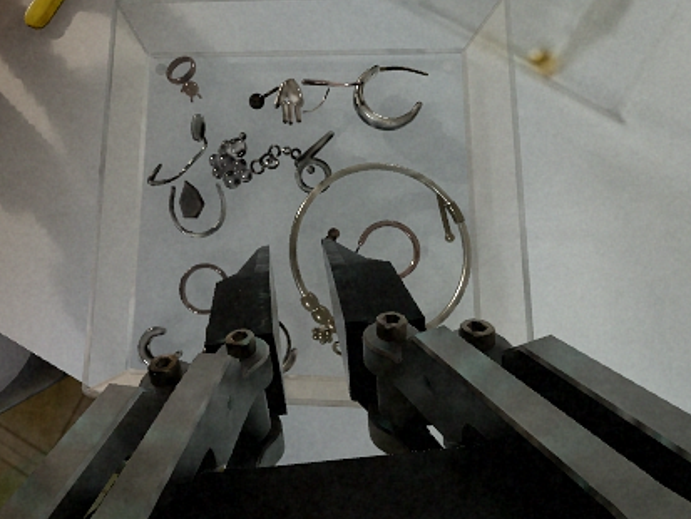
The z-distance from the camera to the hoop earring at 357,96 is 15.2 centimetres.
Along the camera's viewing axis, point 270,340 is 8.3 centimetres out.
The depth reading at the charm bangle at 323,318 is 14.5 centimetres.
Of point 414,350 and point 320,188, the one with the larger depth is point 320,188.
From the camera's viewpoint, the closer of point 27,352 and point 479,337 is point 479,337.
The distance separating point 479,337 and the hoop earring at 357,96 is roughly 10.7 centimetres.
